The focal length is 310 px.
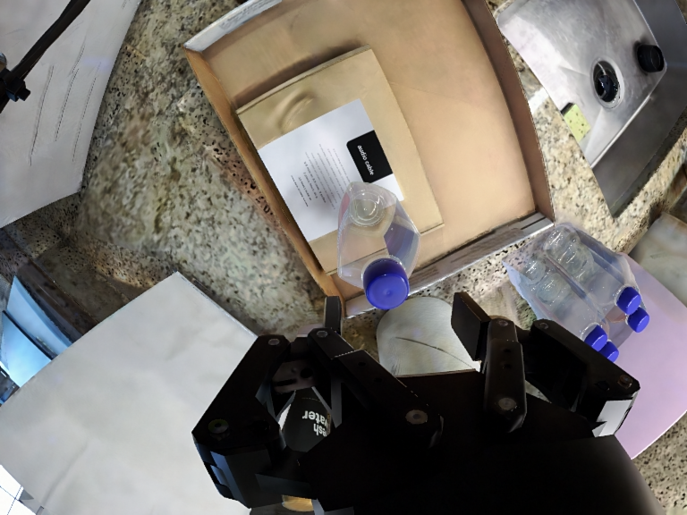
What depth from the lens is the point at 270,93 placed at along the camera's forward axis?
300mm

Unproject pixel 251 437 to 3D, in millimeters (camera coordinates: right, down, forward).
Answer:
(-23, 45, 67)

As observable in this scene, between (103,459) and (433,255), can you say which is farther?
(433,255)

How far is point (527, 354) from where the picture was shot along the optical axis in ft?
0.368

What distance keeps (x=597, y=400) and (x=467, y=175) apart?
346 millimetres

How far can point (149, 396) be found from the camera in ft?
0.794

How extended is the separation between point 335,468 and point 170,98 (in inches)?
16.50

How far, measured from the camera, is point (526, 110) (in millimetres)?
298

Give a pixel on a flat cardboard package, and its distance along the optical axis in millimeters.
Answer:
(353, 139), 326 millimeters

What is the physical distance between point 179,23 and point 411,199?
0.369 m

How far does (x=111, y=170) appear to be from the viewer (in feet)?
1.165

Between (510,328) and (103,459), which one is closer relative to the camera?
(510,328)

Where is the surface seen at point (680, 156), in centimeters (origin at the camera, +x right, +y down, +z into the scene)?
(65.8, -19.7, 33.3)

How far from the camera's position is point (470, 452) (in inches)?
2.40

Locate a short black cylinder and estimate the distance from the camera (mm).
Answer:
(641, 63), 373 mm

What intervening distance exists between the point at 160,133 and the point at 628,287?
615 millimetres

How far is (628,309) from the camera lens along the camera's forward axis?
10.14 inches

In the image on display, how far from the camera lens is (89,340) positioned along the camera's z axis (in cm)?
22.8

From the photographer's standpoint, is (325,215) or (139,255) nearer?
(325,215)

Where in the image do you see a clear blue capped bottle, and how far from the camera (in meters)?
[377, 217], 0.235 meters
